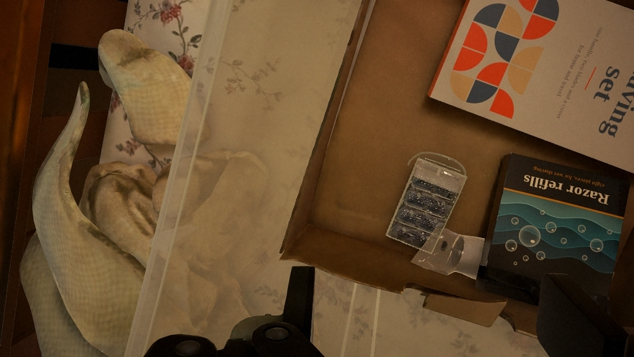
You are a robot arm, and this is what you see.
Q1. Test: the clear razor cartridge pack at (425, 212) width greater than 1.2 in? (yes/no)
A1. Yes.

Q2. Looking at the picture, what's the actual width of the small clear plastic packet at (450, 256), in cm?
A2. About 4.9 cm.

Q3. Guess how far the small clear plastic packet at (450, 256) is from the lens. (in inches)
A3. About 17.8 in.

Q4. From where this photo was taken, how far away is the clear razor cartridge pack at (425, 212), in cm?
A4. About 46.6 cm.

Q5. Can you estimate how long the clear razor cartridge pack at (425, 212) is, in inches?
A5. About 3.5 in.

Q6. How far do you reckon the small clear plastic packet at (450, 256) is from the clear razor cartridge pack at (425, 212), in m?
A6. About 0.043 m.

